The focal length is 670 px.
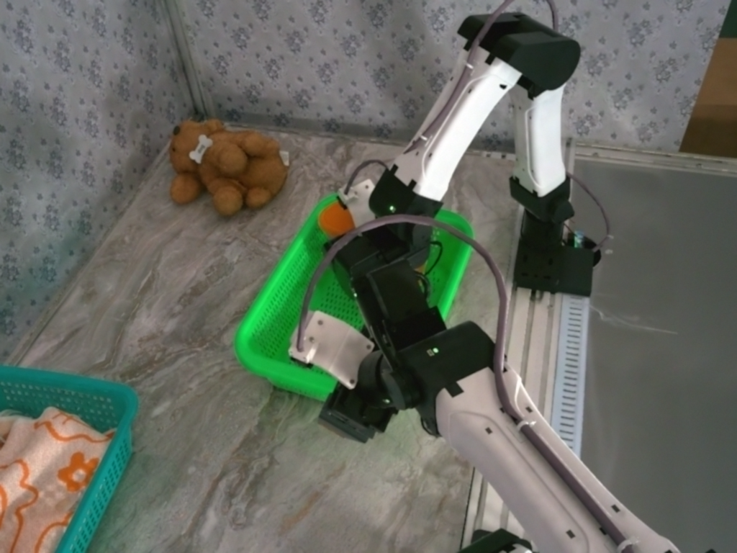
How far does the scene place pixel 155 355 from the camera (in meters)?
1.023

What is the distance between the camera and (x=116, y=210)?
1.275m

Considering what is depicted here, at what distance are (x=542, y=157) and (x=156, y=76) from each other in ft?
2.693

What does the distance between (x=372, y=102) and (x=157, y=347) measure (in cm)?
67.9

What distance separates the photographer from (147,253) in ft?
3.853

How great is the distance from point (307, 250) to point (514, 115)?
1.231ft

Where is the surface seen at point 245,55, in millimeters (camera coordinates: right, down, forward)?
(-254, -458, 1381)

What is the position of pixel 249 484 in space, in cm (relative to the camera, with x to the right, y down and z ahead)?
(-15.6, 27.2, 87.2)

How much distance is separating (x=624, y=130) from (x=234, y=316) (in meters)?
0.815

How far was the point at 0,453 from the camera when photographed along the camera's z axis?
0.825 metres

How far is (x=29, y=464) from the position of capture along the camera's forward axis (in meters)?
0.786

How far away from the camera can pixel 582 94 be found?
125.3 centimetres

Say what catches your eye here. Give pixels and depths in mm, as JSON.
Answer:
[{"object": "brown plush bear", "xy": [219, 165], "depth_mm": 1166}, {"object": "teal plastic basket", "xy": [34, 377], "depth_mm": 879}]

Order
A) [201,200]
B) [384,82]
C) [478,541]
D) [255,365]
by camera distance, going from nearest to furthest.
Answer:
1. [478,541]
2. [255,365]
3. [201,200]
4. [384,82]

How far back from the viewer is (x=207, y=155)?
120.1 cm

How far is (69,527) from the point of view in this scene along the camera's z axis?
73.6cm

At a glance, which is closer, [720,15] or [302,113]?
[720,15]

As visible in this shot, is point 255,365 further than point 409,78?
No
